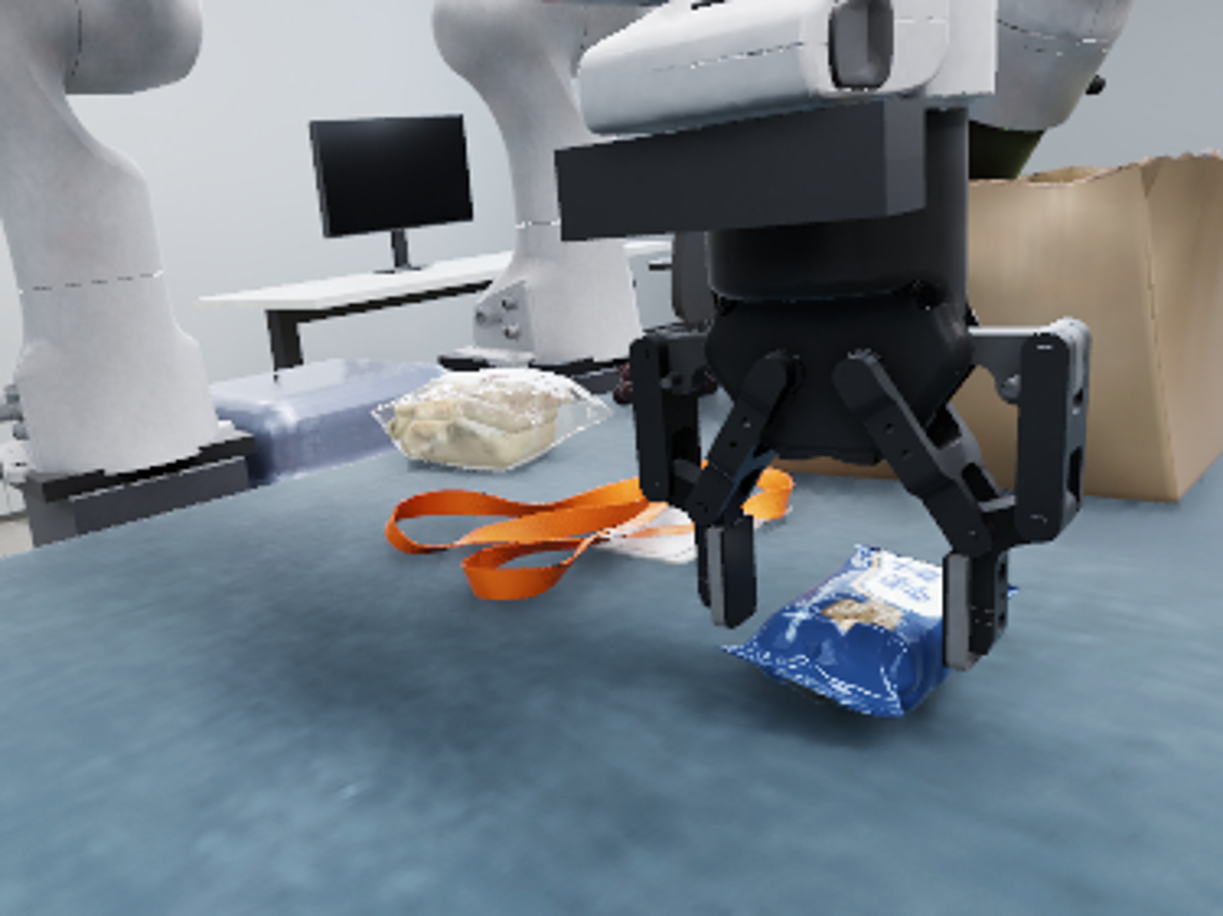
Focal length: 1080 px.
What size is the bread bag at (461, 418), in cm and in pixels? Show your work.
Physical span ≈ 15.7 cm
Edges: (378, 418), (603, 418)
Apparent span = 603 − 378 = 225 px
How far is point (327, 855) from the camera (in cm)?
30.7
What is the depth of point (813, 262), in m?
0.300
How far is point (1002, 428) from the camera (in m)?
0.549
